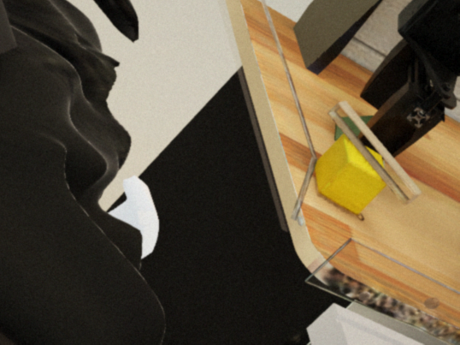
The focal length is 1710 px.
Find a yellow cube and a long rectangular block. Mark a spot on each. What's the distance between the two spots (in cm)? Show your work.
Yellow cube: at (337, 168), depth ~ 96.8 cm
Long rectangular block: at (360, 125), depth ~ 97.5 cm
Difference across the image ~ 2.8 cm
Depth difference = 97.5 - 96.8 = 0.7 cm
Total distance = sqrt(difference across the image**2 + depth difference**2) = sqrt(2.8**2 + 0.7**2) = 2.9 cm
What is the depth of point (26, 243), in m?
0.796
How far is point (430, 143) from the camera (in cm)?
114.3
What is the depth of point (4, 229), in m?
0.793
